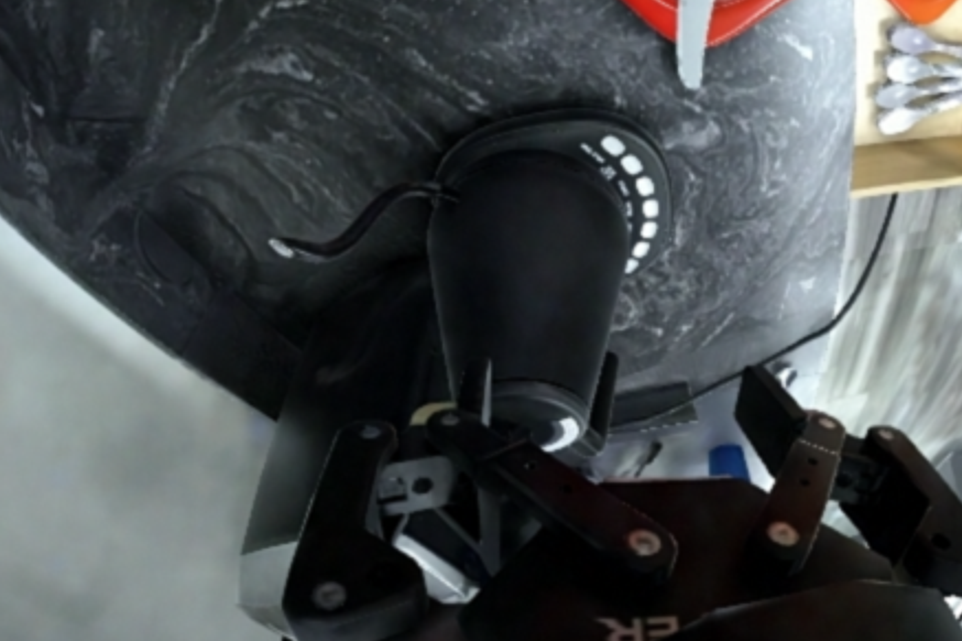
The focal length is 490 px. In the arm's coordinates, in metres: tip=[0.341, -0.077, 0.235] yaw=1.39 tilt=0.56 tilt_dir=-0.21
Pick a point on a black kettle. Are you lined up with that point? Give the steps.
Black kettle: at (533, 287)
Where the gripper would land: (584, 91)
Gap right in the image ≈ -0.028 m
Gap up in the image ≈ -0.050 m
Image right, in the arm's axes = (cos(yaw), sin(yaw)) = (cos(1.39), sin(1.39)) = (0.180, 0.984)
Image up, in the arm's axes = (-sin(yaw), cos(yaw)) = (-0.984, 0.180)
Move = gap right * image right + gap up * image up = -0.028 * (0.180, 0.984) + (-0.050) * (-0.984, 0.180) = (0.044, -0.037) m
Target = tip + move = (0.341, -0.077) + (0.044, -0.037) = (0.385, -0.114) m
Distance to move = sqrt(0.044^2 + (-0.037)^2) = 0.057 m
Lined up (within 0.02 m)? 0.057 >= 0.02, so no
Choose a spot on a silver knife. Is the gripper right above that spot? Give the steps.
Silver knife: at (690, 40)
Where the gripper would land: (584, 91)
Gap right in the image ≈ 0.058 m
Gap up in the image ≈ 0.052 m
Image right, in the arm's axes = (cos(yaw), sin(yaw)) = (cos(1.39), sin(1.39)) = (0.180, 0.984)
Image up, in the arm's axes = (-sin(yaw), cos(yaw)) = (-0.984, 0.180)
Move = gap right * image right + gap up * image up = 0.058 * (0.180, 0.984) + 0.052 * (-0.984, 0.180) = (-0.041, 0.066) m
Target = tip + move = (0.341, -0.077) + (-0.041, 0.066) = (0.300, -0.011) m
Distance to move = sqrt((-0.041)^2 + 0.066^2) = 0.078 m
Lined up (within 0.02 m)? 0.078 >= 0.02, so no
